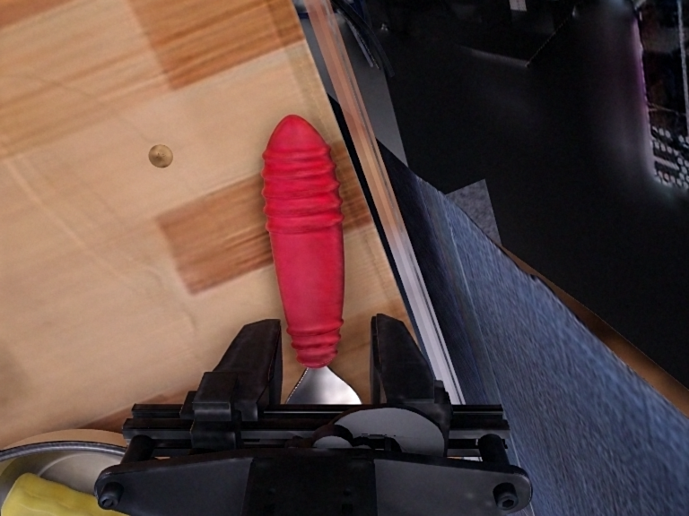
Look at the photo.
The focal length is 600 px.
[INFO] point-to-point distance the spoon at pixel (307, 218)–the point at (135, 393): 9.1 centimeters
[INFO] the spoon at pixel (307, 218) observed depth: 17.7 centimeters
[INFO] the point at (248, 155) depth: 18.3 centimeters
